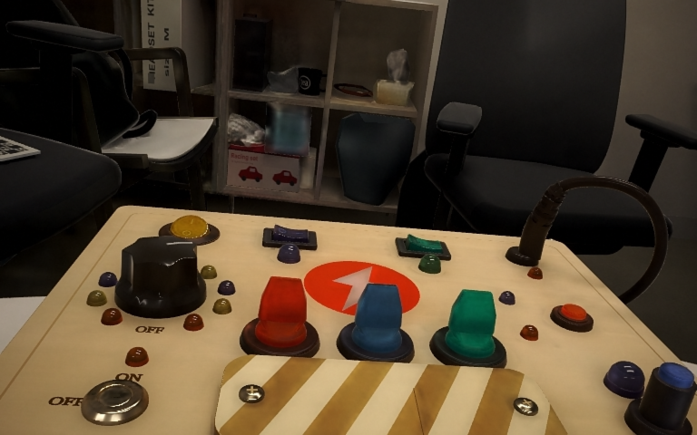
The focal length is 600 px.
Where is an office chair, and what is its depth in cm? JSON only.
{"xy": [42, 200], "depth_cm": 88.2}
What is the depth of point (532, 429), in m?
0.140
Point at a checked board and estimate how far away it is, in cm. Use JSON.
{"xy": [14, 151], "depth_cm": 102.3}
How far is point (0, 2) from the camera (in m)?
1.398
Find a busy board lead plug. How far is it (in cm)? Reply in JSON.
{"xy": [533, 234], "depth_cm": 23.7}
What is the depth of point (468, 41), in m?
1.515
